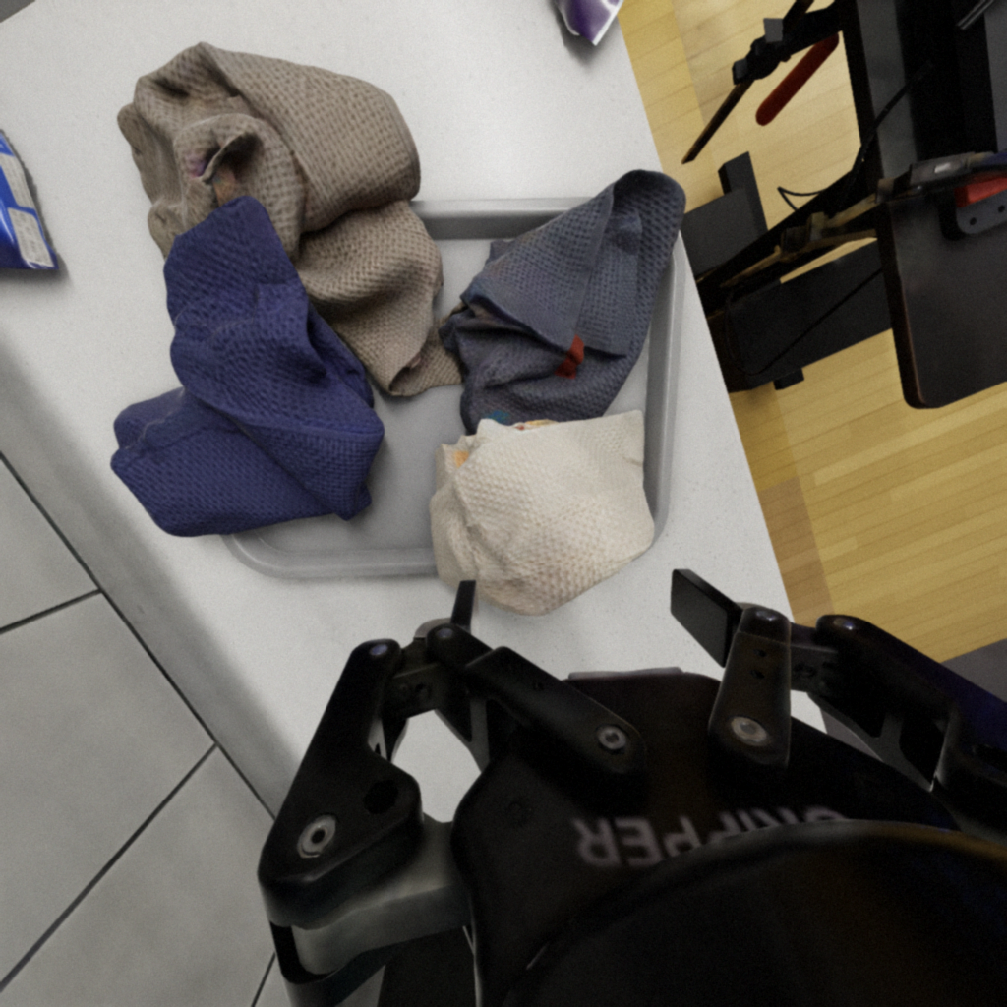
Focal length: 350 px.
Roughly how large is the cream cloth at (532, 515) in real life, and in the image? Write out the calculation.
True size ≈ 17.4 cm
Edge pixels: (430, 522), (648, 509)
Size in pixels = √((648 − 430)² + (522 − 509)²) = 218 px
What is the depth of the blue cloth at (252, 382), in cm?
26.6
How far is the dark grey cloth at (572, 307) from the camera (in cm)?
27.6
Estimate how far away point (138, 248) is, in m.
0.285
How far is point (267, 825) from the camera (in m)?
0.398
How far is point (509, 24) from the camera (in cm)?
25.8
